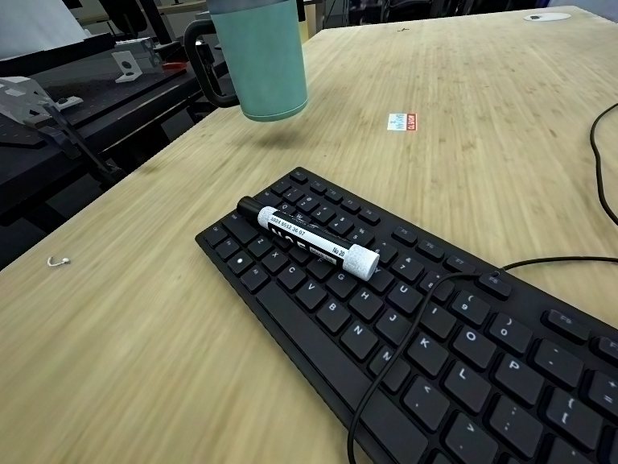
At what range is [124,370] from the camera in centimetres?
14.8

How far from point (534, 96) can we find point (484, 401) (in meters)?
0.432

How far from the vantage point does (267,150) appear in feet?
1.034

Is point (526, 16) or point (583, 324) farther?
point (526, 16)

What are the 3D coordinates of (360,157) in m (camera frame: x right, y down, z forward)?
(0.063, -0.092, 0.276)

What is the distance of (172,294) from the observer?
182 mm

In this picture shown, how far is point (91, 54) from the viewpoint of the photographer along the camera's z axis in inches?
14.85

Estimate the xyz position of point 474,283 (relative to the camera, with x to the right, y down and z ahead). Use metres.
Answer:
(0.100, 0.031, 0.136)

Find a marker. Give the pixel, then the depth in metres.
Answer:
(348, 261), 0.136 metres

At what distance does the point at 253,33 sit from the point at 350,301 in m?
0.257

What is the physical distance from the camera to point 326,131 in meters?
0.330

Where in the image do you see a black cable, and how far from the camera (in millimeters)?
(599,184), 182 millimeters

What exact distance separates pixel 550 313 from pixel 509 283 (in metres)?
0.022

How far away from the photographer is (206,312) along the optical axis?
168mm

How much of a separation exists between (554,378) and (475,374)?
3.4 cm

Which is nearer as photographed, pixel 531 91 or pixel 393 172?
pixel 393 172

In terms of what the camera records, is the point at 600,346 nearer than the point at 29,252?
Yes

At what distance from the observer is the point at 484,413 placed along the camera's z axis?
0.100m

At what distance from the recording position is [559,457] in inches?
3.39

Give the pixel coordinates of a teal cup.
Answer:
[250, 46]
